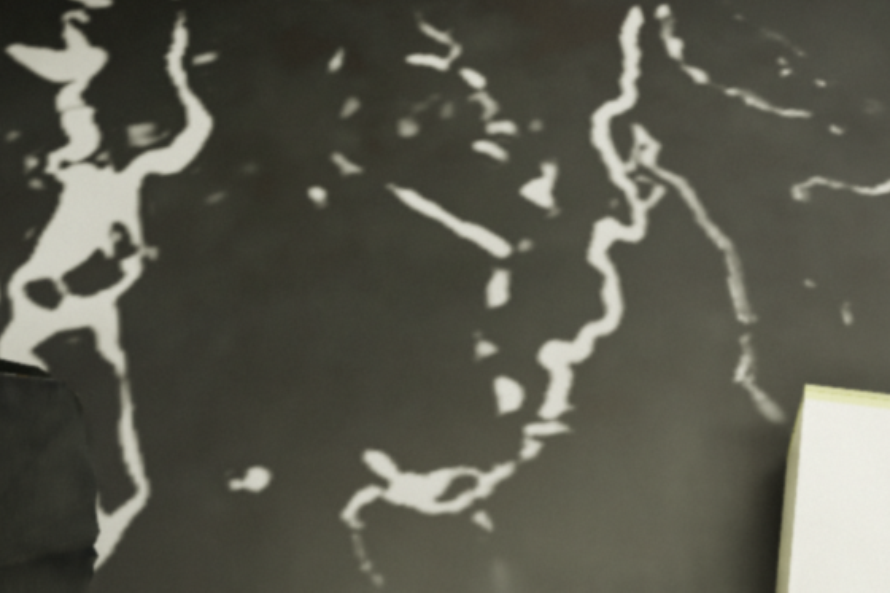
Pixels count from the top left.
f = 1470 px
(1) Is the target, the point at (x=830, y=274), left or right of where the fingers are?
[A] right
[B] left
Solution: A
(2) How far must the jaws travel forward to reach the level of the point at (x=331, y=234)?
[A] 0.06 metres
[B] 0.09 metres
[C] 0.15 metres
[D] 0.26 metres
Solution: B
(3) How far do I shift left or right to line up with the point at (x=868, y=250)?
[A] 0.03 metres left
[B] 0.03 metres right
Solution: B
